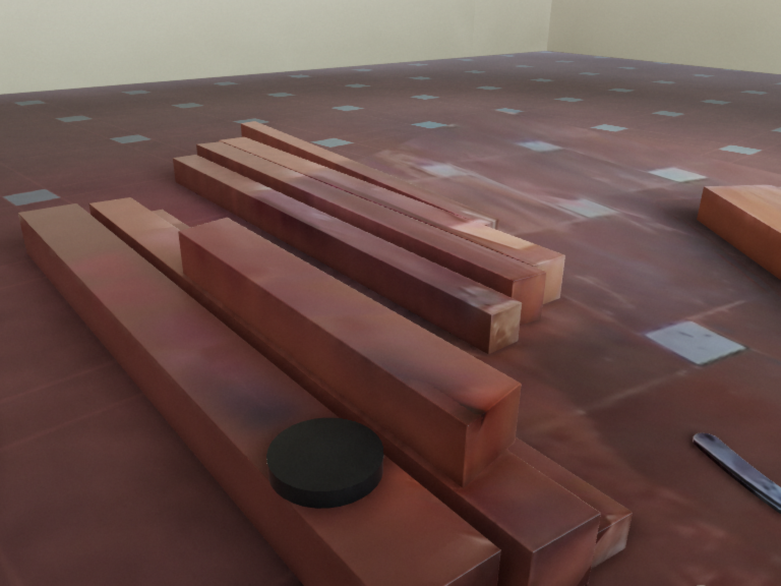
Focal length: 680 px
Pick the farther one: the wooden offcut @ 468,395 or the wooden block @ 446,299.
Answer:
wooden block
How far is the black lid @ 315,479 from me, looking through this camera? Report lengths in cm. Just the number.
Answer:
38.3
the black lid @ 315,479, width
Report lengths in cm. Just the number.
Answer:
6.7
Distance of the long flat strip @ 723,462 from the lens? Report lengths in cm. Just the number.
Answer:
50.4
